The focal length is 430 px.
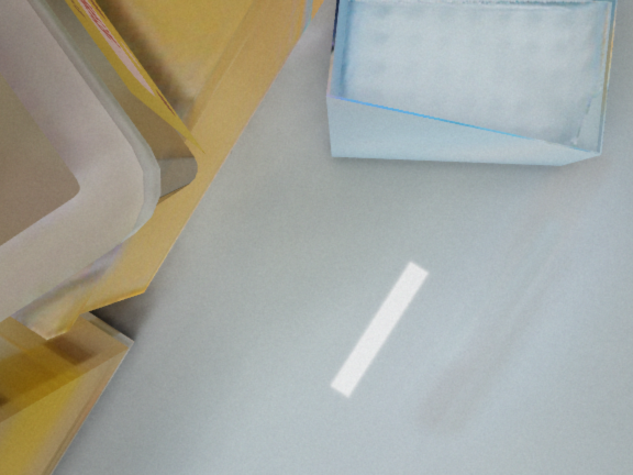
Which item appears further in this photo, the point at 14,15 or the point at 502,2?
the point at 502,2

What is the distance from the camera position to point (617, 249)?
298 millimetres

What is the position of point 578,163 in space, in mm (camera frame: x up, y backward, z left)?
(52, -298, -182)

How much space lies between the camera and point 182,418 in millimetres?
317

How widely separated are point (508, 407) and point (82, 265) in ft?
1.02

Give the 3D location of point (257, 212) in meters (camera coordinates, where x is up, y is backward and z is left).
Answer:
(0.018, -0.310, 0.042)

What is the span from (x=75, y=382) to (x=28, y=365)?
2.2 cm

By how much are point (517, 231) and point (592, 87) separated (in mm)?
100

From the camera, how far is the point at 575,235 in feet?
0.98

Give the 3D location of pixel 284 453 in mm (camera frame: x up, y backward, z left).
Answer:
(-156, -314, 23)

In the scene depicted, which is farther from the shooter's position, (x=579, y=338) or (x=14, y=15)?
(x=579, y=338)

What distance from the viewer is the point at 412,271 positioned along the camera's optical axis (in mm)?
305

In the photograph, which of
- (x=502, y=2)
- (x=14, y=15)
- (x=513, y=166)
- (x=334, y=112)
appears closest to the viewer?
(x=14, y=15)

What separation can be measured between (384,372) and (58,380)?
20.1cm

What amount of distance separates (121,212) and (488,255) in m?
0.28

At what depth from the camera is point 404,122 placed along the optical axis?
198mm

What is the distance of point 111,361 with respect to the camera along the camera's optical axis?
240 mm

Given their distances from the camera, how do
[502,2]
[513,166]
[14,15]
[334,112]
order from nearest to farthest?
1. [14,15]
2. [334,112]
3. [502,2]
4. [513,166]

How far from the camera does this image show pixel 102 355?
0.768 feet

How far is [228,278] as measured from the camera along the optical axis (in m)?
0.31

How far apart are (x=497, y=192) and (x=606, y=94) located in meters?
0.09

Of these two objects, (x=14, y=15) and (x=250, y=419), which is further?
(x=250, y=419)

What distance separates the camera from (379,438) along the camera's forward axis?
1.017 ft
